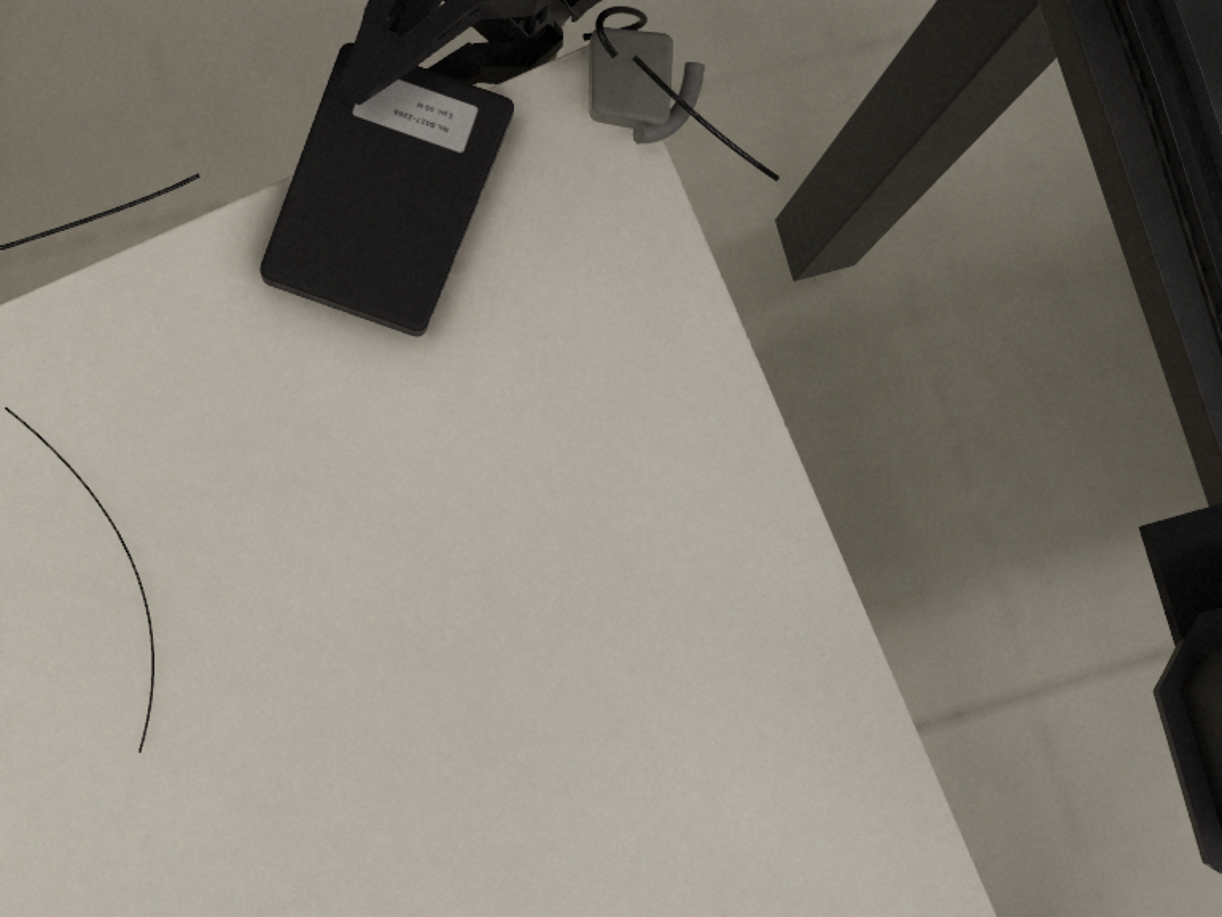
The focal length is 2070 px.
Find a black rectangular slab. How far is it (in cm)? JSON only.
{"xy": [374, 239], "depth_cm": 77.2}
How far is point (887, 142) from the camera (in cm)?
123.8
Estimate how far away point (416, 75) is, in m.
0.78
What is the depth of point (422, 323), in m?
0.77
